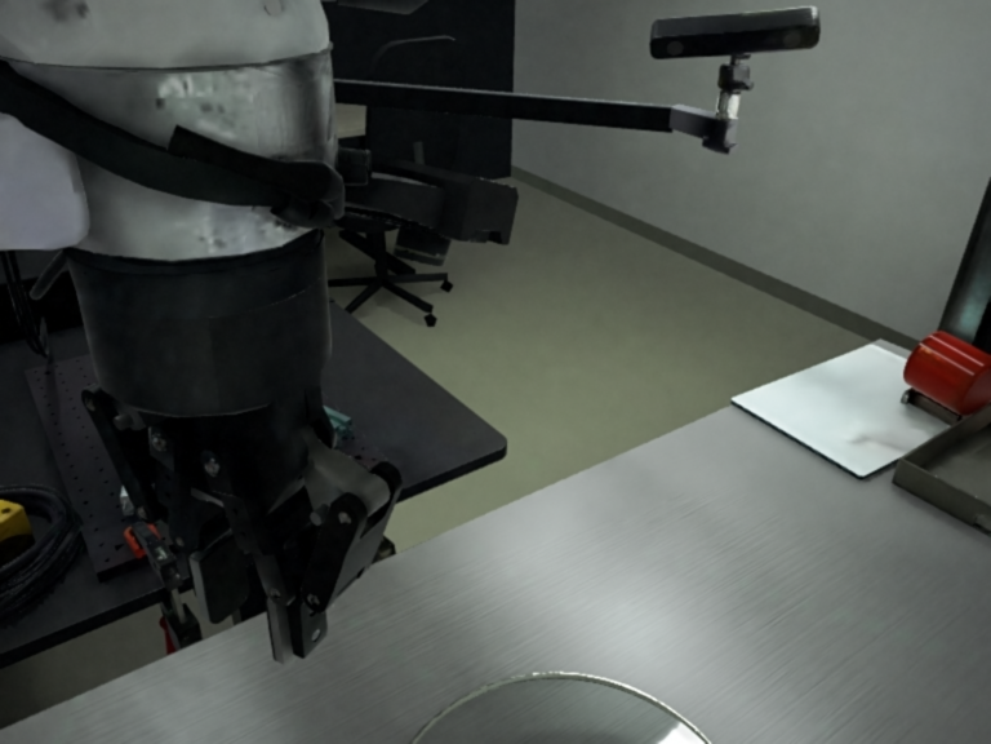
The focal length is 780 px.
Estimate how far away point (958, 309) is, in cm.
111.9
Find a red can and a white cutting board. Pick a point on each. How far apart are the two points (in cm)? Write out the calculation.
Red can: pixel (946, 368), depth ~ 94.5 cm
White cutting board: pixel (827, 423), depth ~ 97.5 cm
Offset across the image ~ 14.7 cm
Depth offset = 97.5 - 94.5 = 3.0 cm
Distance = sqrt(offset across the image**2 + depth offset**2) = sqrt(14.7**2 + 3.0**2) = 15.0 cm
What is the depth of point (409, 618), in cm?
69.7
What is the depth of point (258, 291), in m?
0.217
